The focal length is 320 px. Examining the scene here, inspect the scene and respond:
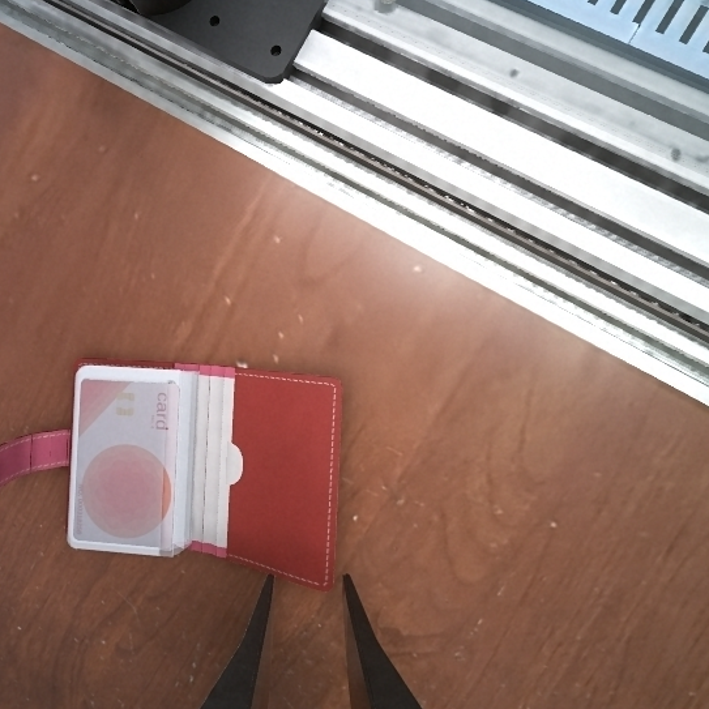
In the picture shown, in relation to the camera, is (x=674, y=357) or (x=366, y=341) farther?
(x=674, y=357)

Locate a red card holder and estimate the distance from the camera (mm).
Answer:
[230, 498], 173 mm

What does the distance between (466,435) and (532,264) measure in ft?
0.331

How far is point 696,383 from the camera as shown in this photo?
20.3cm

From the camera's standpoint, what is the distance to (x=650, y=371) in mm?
202

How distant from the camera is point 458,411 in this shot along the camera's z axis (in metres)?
0.179

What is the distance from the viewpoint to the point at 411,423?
17.9 centimetres

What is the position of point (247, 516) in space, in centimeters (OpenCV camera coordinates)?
(-6.1, 8.3, 17.2)

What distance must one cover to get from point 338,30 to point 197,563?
1.017ft

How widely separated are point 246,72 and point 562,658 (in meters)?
0.342

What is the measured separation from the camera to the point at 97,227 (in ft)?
0.516

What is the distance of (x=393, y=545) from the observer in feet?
0.607

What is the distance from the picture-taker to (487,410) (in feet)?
0.590

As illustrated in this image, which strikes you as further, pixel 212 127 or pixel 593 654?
pixel 593 654

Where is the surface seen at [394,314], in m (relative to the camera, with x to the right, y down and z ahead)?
(0.017, -0.024, 0.172)

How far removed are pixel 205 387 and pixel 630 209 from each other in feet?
0.759

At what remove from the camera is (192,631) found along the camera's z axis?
185mm

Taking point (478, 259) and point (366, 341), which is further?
point (478, 259)
